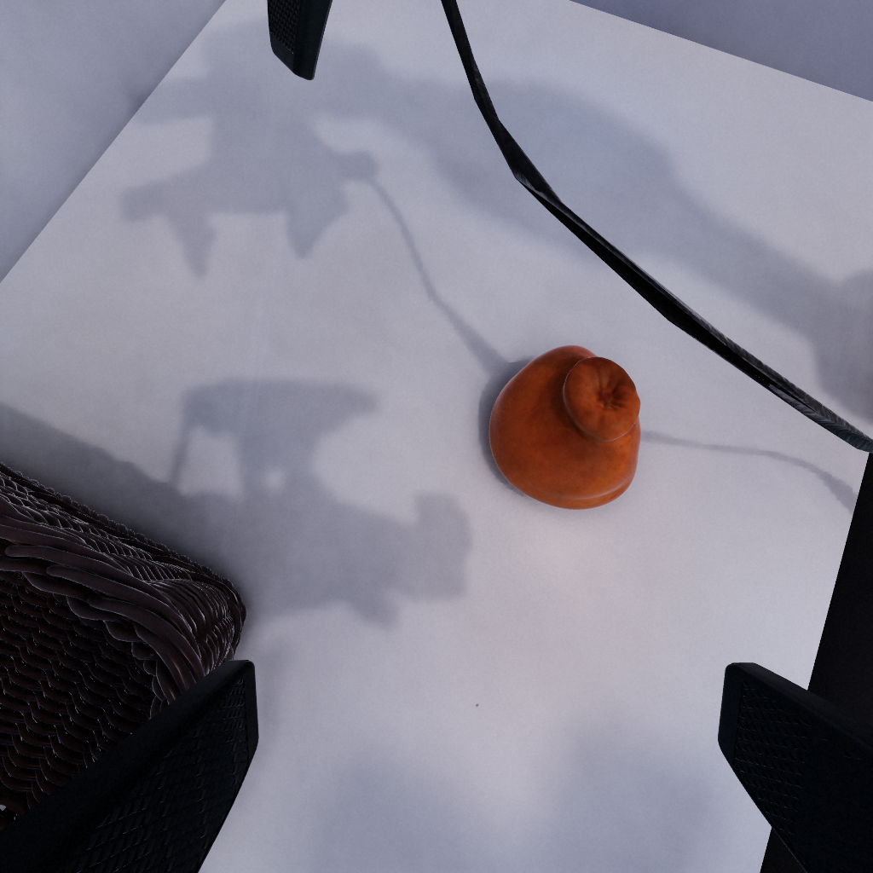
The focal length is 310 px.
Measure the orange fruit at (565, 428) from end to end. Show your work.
Actual span ~ 8.9 cm
Opposite edges: (565, 345), (565, 508)
Span in the image = 508 - 345 = 163 px
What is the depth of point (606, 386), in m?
0.141
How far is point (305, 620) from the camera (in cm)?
18.5
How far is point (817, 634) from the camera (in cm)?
18.0
